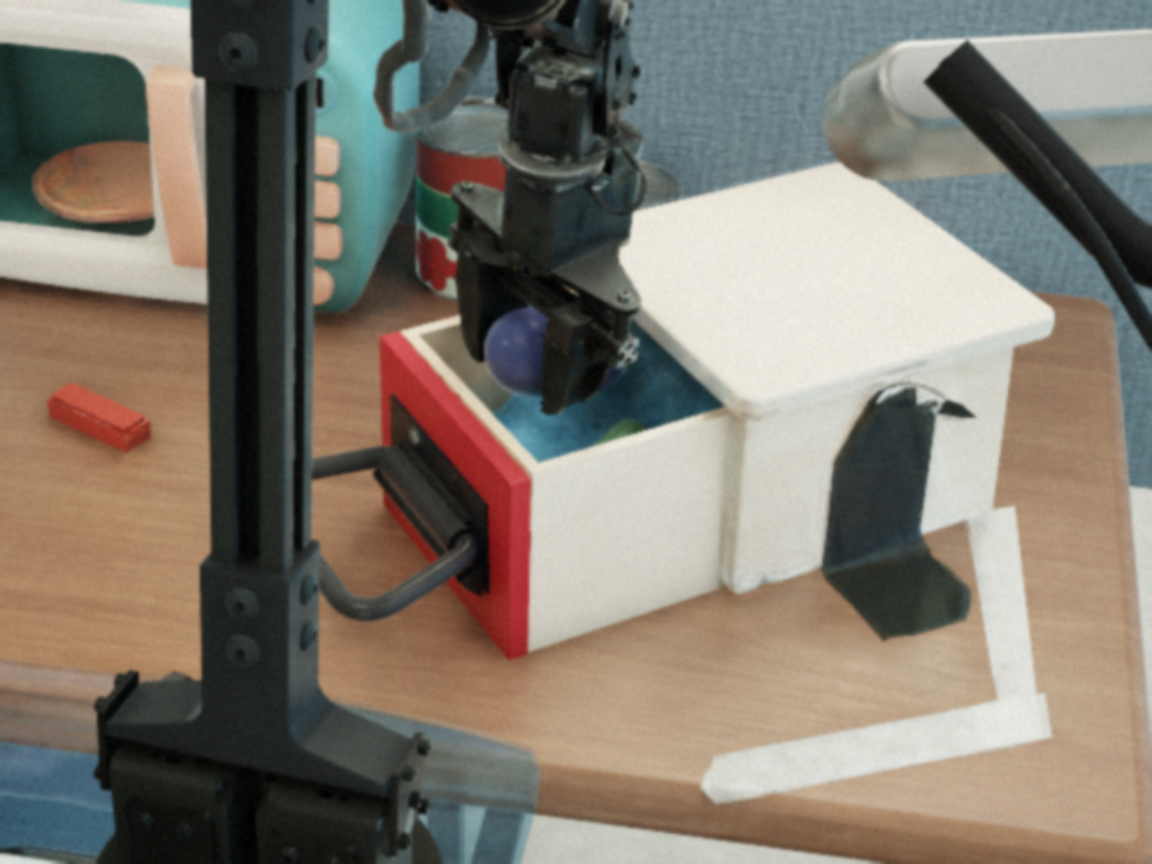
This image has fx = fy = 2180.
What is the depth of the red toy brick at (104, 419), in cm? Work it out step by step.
Actual span ≈ 4.8 cm
Edge pixels: (52, 395), (147, 440)
Span in pixels = √((147 − 52)² + (440 − 395)²) = 105 px
Depth = focal length × actual span / span in pixels = 2180 × 4.8 / 105 = 99.7 cm
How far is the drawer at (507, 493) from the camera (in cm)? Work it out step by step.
Actual span ≈ 15.9 cm
Edge pixels: (342, 451), (723, 549)
Span in pixels = √((723 − 342)² + (549 − 451)²) = 393 px
Depth = focal length × actual span / span in pixels = 2180 × 15.9 / 393 = 88.2 cm
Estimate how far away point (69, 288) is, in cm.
106.8
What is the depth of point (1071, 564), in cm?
91.3
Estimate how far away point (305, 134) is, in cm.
50.9
